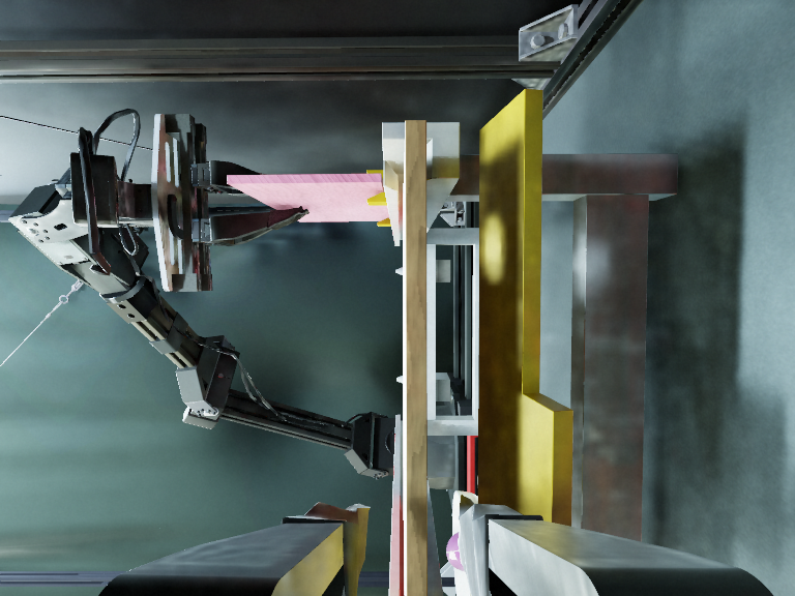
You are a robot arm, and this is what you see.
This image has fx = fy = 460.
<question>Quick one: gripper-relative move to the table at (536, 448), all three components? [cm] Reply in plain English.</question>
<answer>3.5 centimetres to the right, 1.6 centimetres up and 0.6 centimetres forward, gripper frame.</answer>
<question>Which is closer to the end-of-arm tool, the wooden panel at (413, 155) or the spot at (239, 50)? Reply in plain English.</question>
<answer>The wooden panel at (413, 155) is closer.</answer>
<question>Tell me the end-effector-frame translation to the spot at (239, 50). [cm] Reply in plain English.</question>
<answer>The hand-frame displacement from the fingertips to the spot at (239, 50) is 11.0 centimetres to the left, 21.6 centimetres up and 19.3 centimetres forward.</answer>
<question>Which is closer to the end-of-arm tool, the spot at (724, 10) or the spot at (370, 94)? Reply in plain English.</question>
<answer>The spot at (724, 10) sits closer.</answer>
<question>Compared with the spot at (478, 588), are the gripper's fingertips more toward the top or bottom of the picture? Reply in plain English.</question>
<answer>The gripper's fingertips are nearer the top of the picture than the spot at (478, 588).</answer>
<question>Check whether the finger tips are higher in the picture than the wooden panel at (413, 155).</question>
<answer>No.</answer>
